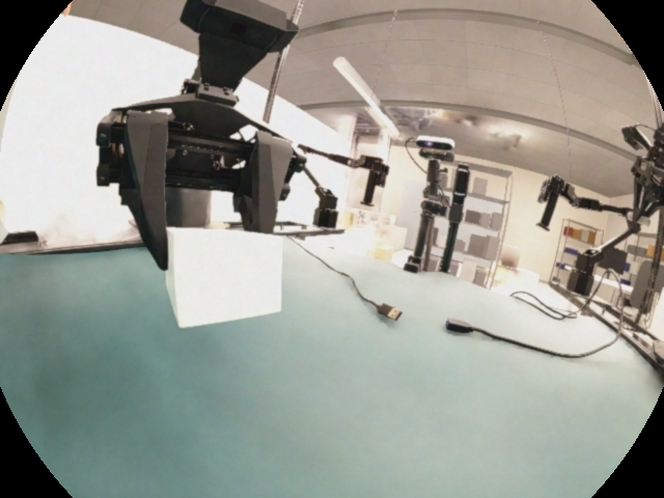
Q: What distance separates the white carton at 251,266 from the point at 264,433?
A: Close to 8.9 centimeters.
Q: What distance separates the point at 533,399 from the point at 425,193?
A: Close to 44.8 centimeters.
Q: What distance separates the point at 224,342 from the point at 369,392?
A: Close to 11.5 centimeters.
Q: What distance separates the point at 53,265 from the point at 266,328?
A: Close to 31.0 centimeters.
